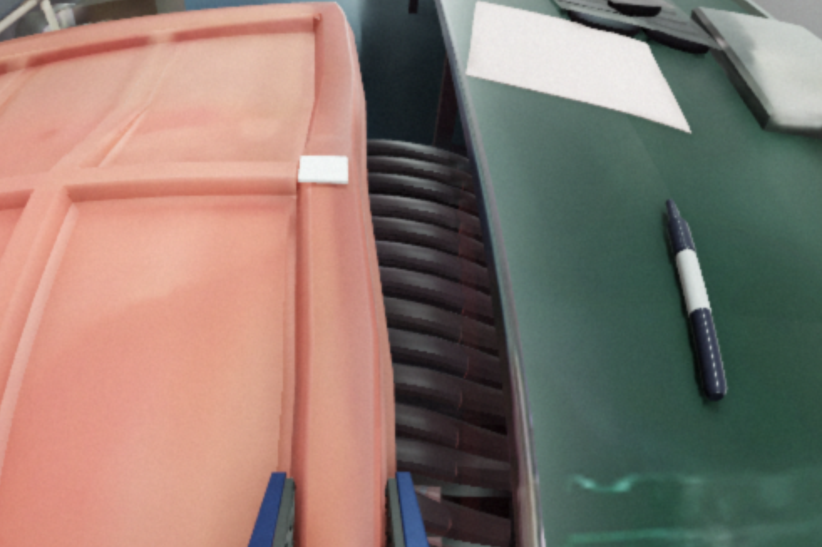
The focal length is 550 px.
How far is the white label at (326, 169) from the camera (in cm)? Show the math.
True size ≈ 1.7 cm
Edge pixels: (300, 169), (347, 169)
Size in pixels = 347 - 300 = 47 px
Distance from the camera = focal length · true size / size in pixels = 550 · 1.7 / 47 = 19.9 cm
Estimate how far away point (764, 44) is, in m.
0.456
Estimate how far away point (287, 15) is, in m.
0.329
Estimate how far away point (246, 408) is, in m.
0.153
